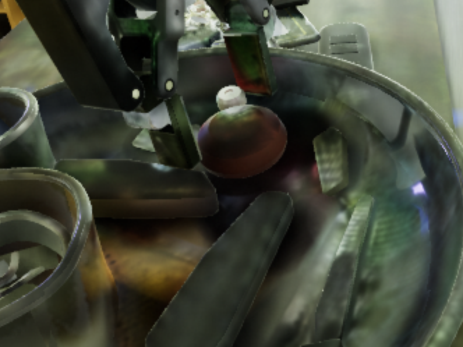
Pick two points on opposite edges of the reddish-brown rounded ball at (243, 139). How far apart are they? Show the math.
Real size: about 4.3 cm
Edge pixels: (206, 120), (280, 158)
Size in pixels = sqrt((280 - 206)^2 + (158 - 120)^2) = 83 px
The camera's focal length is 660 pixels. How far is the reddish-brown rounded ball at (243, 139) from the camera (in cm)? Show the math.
Depth = focal length * real size / size in pixels = 660 * 4.3 / 83 = 34.2 cm
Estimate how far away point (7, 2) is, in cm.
191.4
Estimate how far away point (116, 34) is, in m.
0.274
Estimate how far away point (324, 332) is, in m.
0.243
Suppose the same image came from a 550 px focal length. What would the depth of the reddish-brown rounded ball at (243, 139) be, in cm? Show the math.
Depth = focal length * real size / size in pixels = 550 * 4.3 / 83 = 28.5 cm
